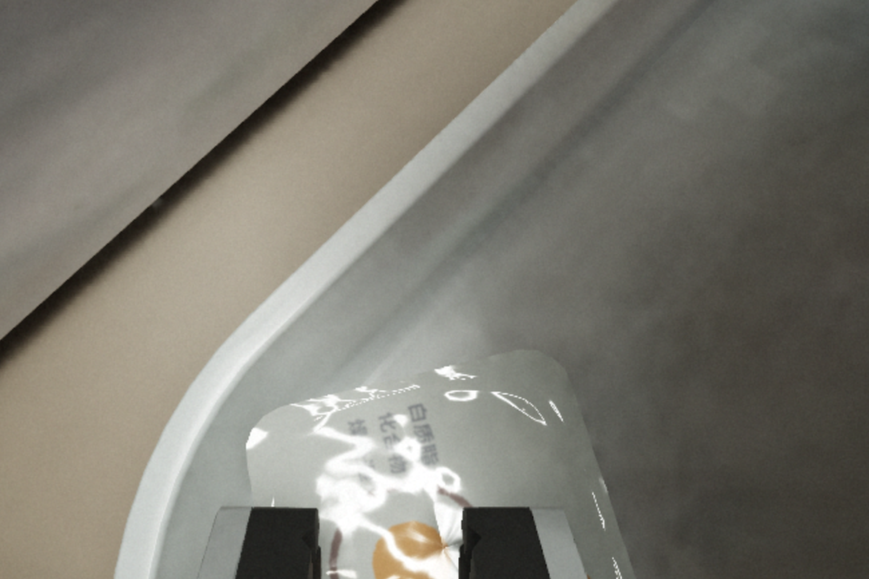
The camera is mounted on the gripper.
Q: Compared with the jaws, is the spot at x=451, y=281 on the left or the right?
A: right
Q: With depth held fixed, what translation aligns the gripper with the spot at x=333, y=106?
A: 1.7 cm to the left, then 3.6 cm up
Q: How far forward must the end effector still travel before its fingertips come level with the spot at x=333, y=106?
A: approximately 15.8 cm
